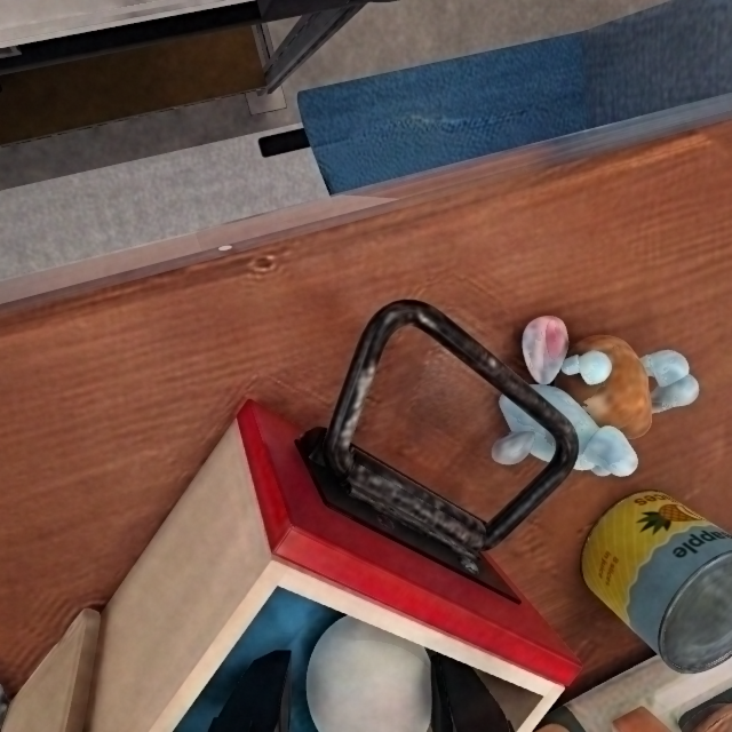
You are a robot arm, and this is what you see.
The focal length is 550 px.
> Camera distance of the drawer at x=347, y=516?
15.3 centimetres
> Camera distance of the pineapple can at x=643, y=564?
24.8 centimetres
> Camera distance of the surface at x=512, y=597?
18.3 centimetres
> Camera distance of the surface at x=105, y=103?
57.8 centimetres
